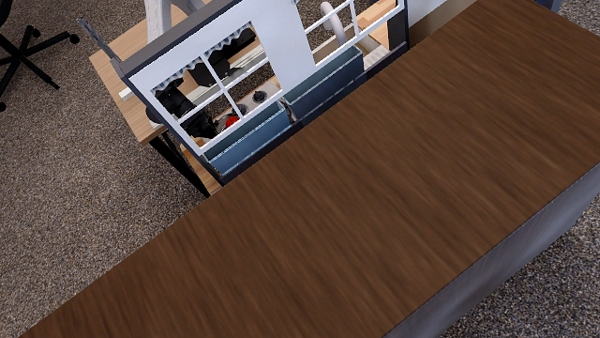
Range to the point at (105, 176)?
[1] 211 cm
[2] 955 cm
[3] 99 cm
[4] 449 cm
1
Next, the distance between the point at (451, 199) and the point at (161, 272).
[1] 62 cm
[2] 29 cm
1
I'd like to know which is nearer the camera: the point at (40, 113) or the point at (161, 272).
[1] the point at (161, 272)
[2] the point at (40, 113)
1
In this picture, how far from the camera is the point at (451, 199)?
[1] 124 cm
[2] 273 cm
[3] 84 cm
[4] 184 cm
3
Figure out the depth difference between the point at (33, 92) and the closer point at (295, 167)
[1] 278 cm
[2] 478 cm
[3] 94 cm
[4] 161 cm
4
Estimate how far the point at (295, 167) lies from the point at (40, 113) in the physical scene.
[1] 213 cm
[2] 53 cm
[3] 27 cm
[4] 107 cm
1
